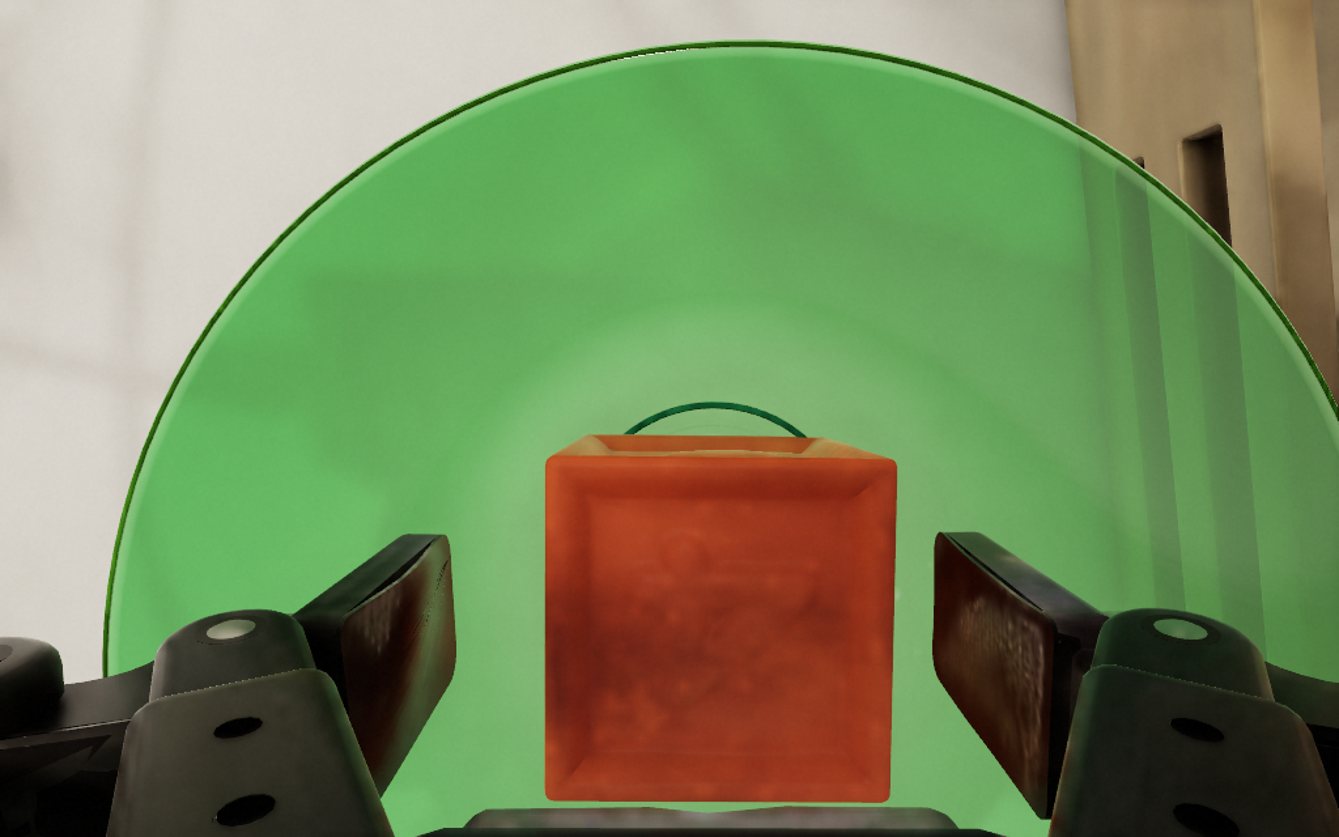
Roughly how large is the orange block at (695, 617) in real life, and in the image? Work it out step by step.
Physical span ≈ 5.3 cm
Endpoints: (545, 617), (894, 619)
Apparent span = sqrt((894 - 545)^2 + (619 - 617)^2) = 349 px
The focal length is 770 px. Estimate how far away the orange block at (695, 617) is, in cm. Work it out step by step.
Depth = focal length * physical span / apparent span = 770 * 5.3 / 349 = 11.7 cm
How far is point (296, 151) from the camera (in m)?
0.168
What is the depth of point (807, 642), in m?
0.120
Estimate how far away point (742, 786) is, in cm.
11.8
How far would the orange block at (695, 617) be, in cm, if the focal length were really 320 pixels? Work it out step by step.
Depth = focal length * physical span / apparent span = 320 * 5.3 / 349 = 4.9 cm
